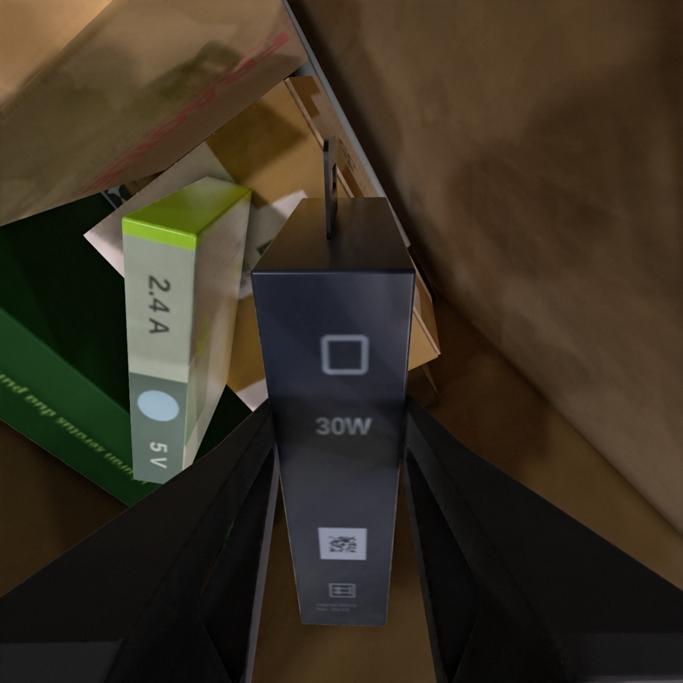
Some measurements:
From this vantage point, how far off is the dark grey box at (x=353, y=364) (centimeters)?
9.2 cm
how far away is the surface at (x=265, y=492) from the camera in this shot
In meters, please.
0.097 m
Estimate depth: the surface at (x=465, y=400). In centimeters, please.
25.8 cm
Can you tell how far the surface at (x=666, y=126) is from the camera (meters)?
0.061 m
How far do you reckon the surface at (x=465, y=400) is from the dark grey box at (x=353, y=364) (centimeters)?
18.8 cm
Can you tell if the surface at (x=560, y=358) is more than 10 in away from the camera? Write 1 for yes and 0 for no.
0
